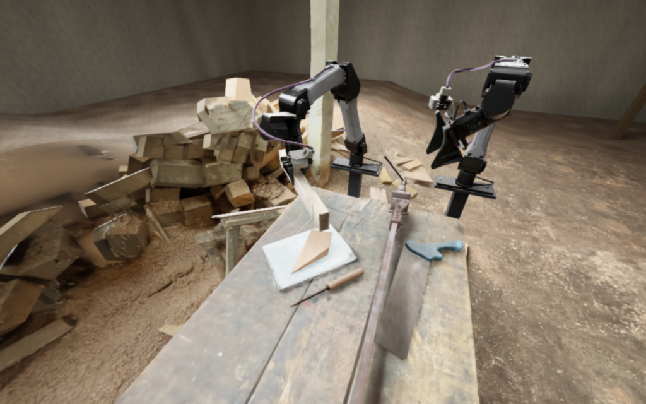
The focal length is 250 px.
whether the wood block located at [234, 92] is farther from the viewer than the long light brown wooden plank located at [319, 209]
(Y/N) -> Y.
How far is it from the wooden sawhorse located at [270, 214] over to the surface at [347, 161]? Report lengths in centimeters. -> 45.3 cm.
In the actual world, the wood block located at [234, 92] is how far from the tapered wooden offcut located at [316, 238]? Report lengths in centimeters. -> 72.5 cm.
Find the distance between the blue handled handsaw located at [404, 284] and the long light brown wooden plank located at [319, 209]. Report lengths in centimeters. -> 29.2 cm.
Calculate the distance from the white rectangular slab located at [282, 265] to the surface at [393, 299]. Report lengths in centimeters. -> 30.1 cm.
The surface at [299, 135] closer than 30 cm to the lens? (Y/N) -> N.
